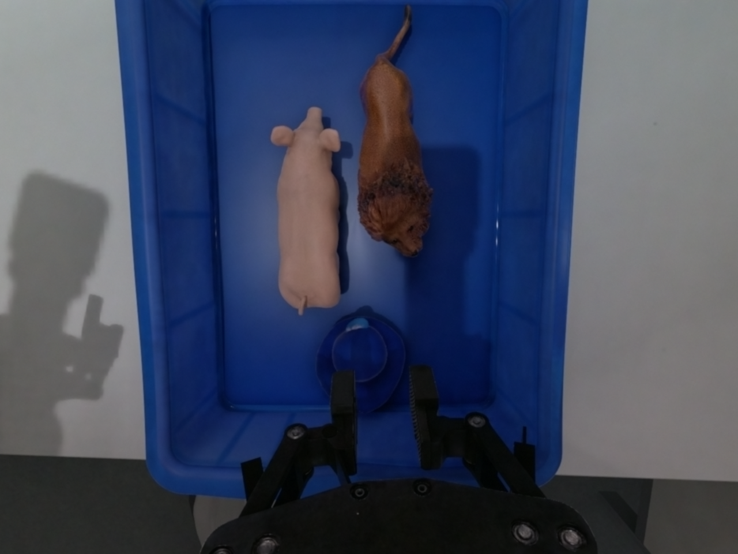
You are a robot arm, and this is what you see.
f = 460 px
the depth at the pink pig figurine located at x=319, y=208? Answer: Approx. 208 millimeters.
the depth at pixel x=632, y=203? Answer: Approx. 258 millimeters.
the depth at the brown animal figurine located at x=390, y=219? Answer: Approx. 183 millimeters.
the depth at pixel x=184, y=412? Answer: Approx. 214 millimeters.
